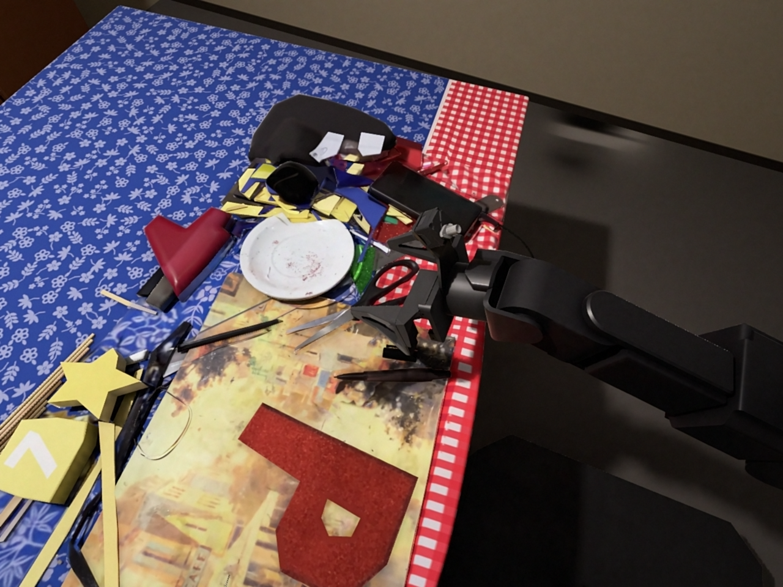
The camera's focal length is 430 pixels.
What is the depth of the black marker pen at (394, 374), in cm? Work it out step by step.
Physical size ≈ 13.9 cm
Edges: (334, 377), (450, 373)
Size in pixels = √((450 − 334)² + (377 − 373)²) = 116 px
Distance from the camera = focal length × physical size / size in pixels = 430 × 13.9 / 116 = 51.5 cm
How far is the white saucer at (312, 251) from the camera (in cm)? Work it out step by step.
Physical size ≈ 15.2 cm
Edges: (241, 250), (351, 264)
Size in pixels = √((351 − 241)² + (264 − 250)²) = 111 px
Distance from the camera = focal length × physical size / size in pixels = 430 × 15.2 / 111 = 58.9 cm
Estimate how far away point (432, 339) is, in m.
0.455
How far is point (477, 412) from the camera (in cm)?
125.2
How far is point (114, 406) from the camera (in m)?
0.493
